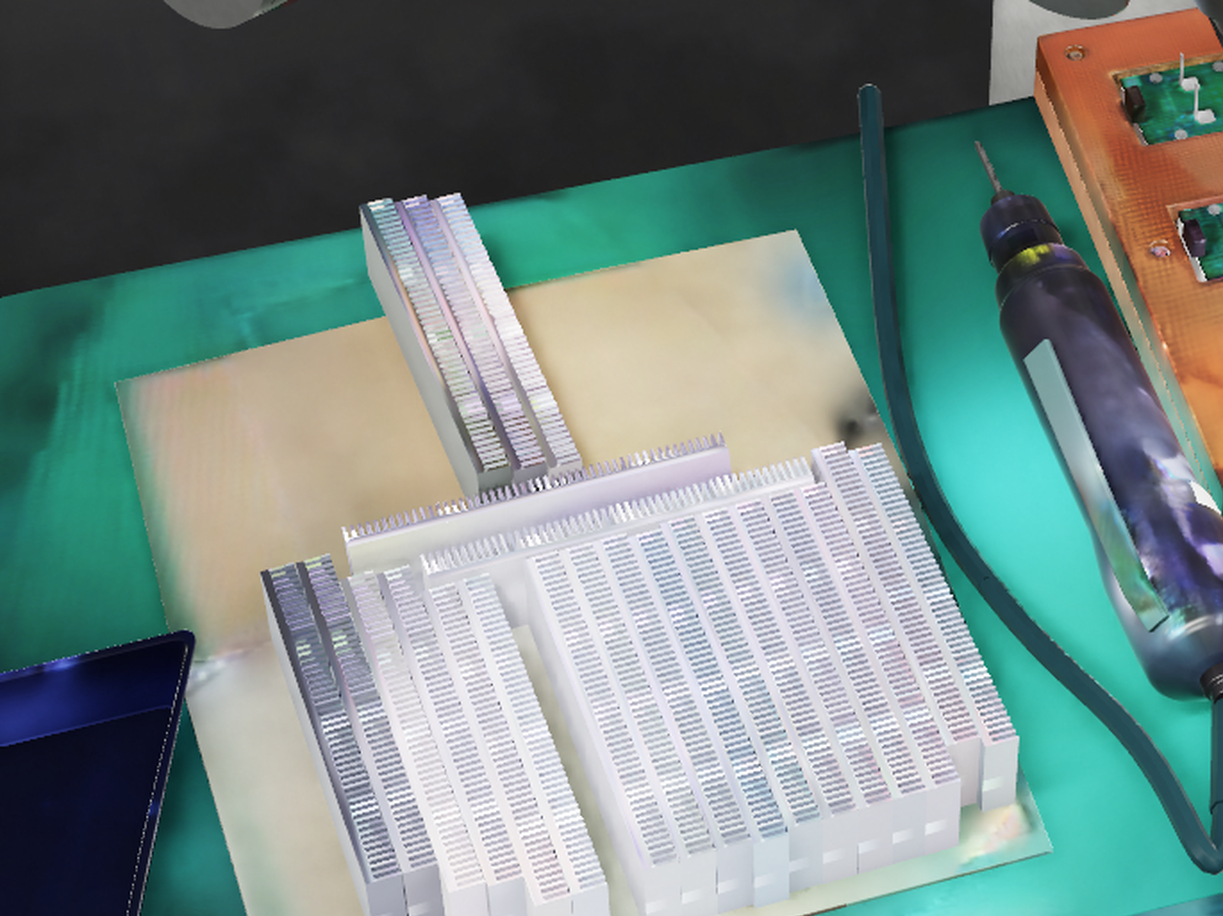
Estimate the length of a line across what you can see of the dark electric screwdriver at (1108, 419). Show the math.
True size ~ 5.0 cm
Endpoints: (1049, 446), (1158, 398)
Size in the image = sqrt((1158 - 1049)**2 + (446 - 398)**2) = 119 px
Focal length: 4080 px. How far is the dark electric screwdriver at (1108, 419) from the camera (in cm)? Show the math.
Depth = focal length * true size / size in the image = 4080 * 5.0 / 119 = 171.4 cm
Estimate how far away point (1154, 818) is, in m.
1.64
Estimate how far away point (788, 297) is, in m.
1.81
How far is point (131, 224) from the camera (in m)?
2.86
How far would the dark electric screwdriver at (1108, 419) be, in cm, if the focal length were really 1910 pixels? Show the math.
Depth = focal length * true size / size in the image = 1910 * 5.0 / 119 = 80.3 cm
